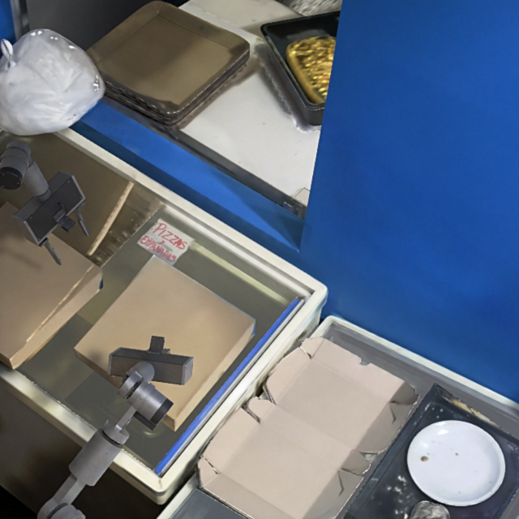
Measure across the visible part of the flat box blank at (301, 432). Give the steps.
Actual size ~ 32.4 cm
Edges: (253, 397), (363, 477)
Size in pixels = sqrt((363 - 253)**2 + (477 - 397)**2) = 136 px
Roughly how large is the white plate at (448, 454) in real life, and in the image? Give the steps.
Actual size ~ 21.5 cm
Edges: (407, 463), (505, 463)
Size in pixels = 505 - 407 = 98 px
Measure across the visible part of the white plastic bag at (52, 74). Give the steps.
Actual size ~ 28.3 cm
Edges: (52, 30), (52, 132)
Size in pixels = 132 - 30 = 102 px
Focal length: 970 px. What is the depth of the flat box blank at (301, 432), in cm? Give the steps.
Distance from the camera = focal length * actual size / size in pixels = 970 * 32.4 / 136 = 231.1 cm
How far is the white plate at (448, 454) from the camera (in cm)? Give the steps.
Distance from the camera = focal length * actual size / size in pixels = 970 * 21.5 / 98 = 212.8 cm
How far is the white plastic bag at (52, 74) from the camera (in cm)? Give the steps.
Distance from the camera = focal length * actual size / size in pixels = 970 * 28.3 / 102 = 269.1 cm
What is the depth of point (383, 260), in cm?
225.2
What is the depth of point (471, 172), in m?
1.920
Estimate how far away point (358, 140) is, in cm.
206.2
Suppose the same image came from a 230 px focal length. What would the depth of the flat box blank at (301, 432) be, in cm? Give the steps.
Distance from the camera = focal length * actual size / size in pixels = 230 * 32.4 / 136 = 54.8 cm
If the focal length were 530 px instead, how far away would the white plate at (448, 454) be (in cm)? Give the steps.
Distance from the camera = focal length * actual size / size in pixels = 530 * 21.5 / 98 = 116.3 cm
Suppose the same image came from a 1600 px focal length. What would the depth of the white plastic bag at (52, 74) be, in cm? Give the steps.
Distance from the camera = focal length * actual size / size in pixels = 1600 * 28.3 / 102 = 443.9 cm
